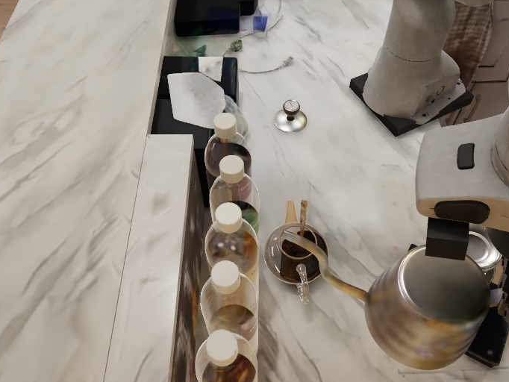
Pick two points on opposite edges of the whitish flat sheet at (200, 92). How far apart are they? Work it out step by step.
Physical span ≈ 9.3 cm
Opposite edges: (170, 95), (223, 91)
Span in pixels = √((223 - 170)² + (95 - 91)²) = 53 px
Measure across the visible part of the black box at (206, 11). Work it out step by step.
Physical span ≈ 20.7 cm
Opposite edges: (175, 11), (255, 11)
Span in pixels = 255 - 175 = 80 px
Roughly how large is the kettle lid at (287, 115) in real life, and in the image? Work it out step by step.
Physical span ≈ 6.3 cm
Opposite edges: (282, 106), (296, 132)
Span in pixels = √((296 - 282)² + (132 - 106)²) = 30 px
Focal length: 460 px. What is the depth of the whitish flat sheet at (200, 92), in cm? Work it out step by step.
Distance from the camera = focal length · physical span / span in pixels = 460 · 9.3 / 53 = 80.7 cm
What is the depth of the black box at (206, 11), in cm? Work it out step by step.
Distance from the camera = focal length · physical span / span in pixels = 460 · 20.7 / 80 = 119.0 cm
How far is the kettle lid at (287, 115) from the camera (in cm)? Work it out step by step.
Distance from the camera = focal length · physical span / span in pixels = 460 · 6.3 / 30 = 96.6 cm
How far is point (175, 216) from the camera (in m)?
0.617
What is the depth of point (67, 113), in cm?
73.0
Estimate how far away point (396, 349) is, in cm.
47.4
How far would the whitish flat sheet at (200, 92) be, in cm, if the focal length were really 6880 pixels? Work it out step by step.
Distance from the camera = focal length · physical span / span in pixels = 6880 · 9.3 / 53 = 1207.2 cm
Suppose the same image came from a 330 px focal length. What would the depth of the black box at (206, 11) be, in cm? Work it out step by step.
Distance from the camera = focal length · physical span / span in pixels = 330 · 20.7 / 80 = 85.4 cm
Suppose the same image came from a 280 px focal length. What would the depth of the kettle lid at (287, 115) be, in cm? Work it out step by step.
Distance from the camera = focal length · physical span / span in pixels = 280 · 6.3 / 30 = 58.8 cm
